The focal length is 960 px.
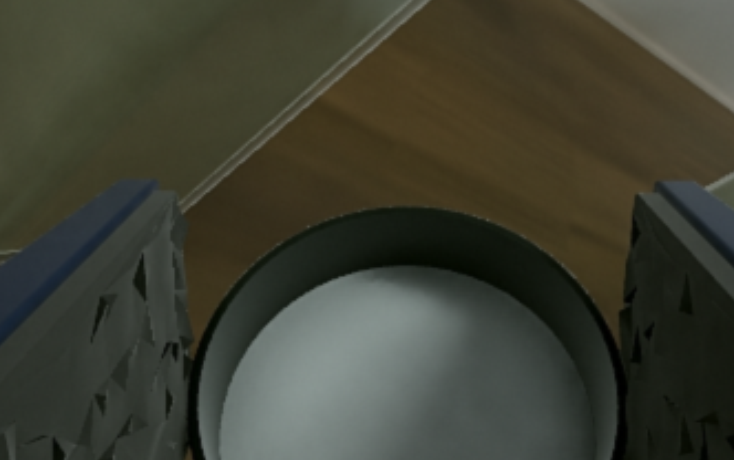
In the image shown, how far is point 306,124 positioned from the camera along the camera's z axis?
0.223m

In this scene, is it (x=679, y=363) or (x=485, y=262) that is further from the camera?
(x=485, y=262)

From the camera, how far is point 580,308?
9.5 cm

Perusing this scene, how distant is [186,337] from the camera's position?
3.56 inches

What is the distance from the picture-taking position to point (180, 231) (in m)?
0.088

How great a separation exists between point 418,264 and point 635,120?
0.817 feet

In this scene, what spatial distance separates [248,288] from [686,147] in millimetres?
292

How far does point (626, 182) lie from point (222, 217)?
165mm

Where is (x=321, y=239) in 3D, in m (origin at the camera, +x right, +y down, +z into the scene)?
(-0.005, 0.001, 0.100)

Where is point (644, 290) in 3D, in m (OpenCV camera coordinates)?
(0.024, 0.005, 0.082)

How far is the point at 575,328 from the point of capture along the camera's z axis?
9.8 centimetres

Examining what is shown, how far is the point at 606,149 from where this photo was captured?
315 millimetres

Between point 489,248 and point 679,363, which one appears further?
point 489,248

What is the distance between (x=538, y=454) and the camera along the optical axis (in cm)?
9.6

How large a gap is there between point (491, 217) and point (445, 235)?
0.155m

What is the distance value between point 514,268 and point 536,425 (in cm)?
1.7

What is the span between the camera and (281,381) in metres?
0.101

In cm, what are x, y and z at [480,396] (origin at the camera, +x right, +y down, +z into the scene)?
(1.2, 1.7, 10.0)

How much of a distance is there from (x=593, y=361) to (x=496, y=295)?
1.5 centimetres

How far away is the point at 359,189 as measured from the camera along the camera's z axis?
0.225 meters
